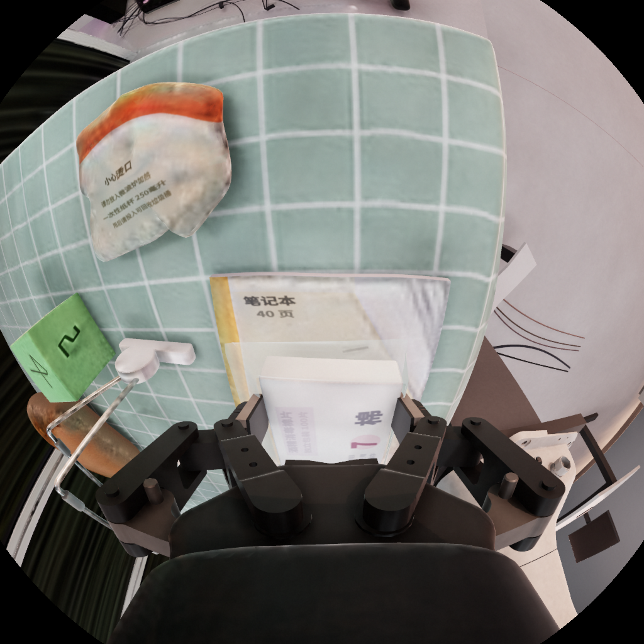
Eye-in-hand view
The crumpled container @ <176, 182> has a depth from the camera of 10.3 cm.
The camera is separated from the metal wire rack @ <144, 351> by 16.9 cm.
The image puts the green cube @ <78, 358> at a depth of 15.2 cm.
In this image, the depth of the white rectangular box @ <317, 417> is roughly 14.3 cm.
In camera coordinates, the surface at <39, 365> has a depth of 12.4 cm.
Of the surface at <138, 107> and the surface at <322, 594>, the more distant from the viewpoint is the surface at <138, 107>.
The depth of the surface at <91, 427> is 22.5 cm.
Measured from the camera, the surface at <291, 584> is 1.7 cm away.
